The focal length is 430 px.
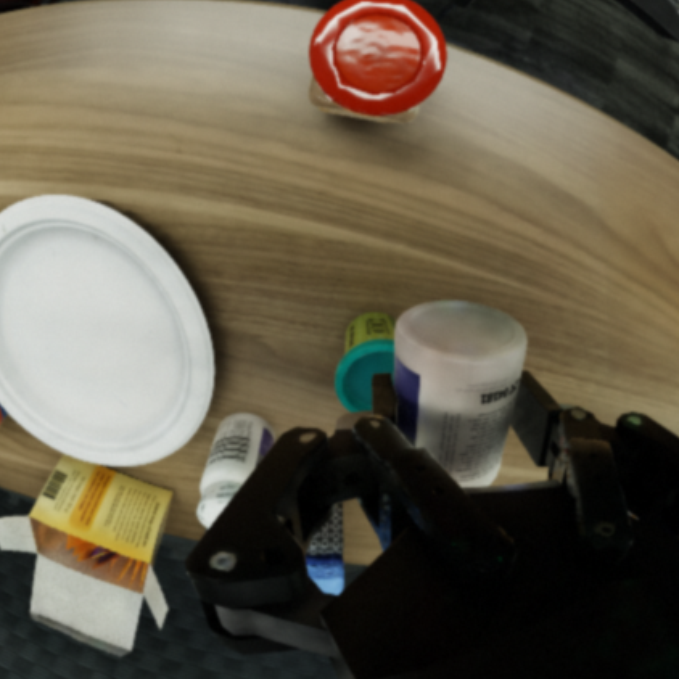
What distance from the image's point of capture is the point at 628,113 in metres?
1.08

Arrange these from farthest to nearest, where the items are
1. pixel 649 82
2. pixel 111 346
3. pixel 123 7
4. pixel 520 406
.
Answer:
pixel 649 82 > pixel 111 346 > pixel 123 7 > pixel 520 406

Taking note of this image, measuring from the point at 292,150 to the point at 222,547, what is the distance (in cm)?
21.2

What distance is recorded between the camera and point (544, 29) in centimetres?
98.4

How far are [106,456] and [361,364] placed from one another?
22.7cm

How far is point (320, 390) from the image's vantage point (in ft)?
1.00

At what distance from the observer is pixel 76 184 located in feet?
0.75

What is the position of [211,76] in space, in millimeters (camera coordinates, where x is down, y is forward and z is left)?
(-149, 206, 71)

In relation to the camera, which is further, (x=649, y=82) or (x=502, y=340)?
(x=649, y=82)

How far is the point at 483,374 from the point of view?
0.12 meters

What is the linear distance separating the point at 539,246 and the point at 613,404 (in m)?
0.17

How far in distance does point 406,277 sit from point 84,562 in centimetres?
36.7

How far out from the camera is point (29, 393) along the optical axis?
0.30 metres

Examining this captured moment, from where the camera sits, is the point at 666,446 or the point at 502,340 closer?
the point at 666,446

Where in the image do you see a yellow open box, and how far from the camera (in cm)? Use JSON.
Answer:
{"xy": [110, 617], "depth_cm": 30.2}

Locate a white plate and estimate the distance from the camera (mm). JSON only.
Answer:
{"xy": [52, 346], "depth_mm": 282}

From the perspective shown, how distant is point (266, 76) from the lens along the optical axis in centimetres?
20.7

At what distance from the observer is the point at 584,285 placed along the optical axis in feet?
0.87

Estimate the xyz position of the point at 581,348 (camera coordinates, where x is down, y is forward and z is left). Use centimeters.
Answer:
(0.3, 28.8, -18.0)
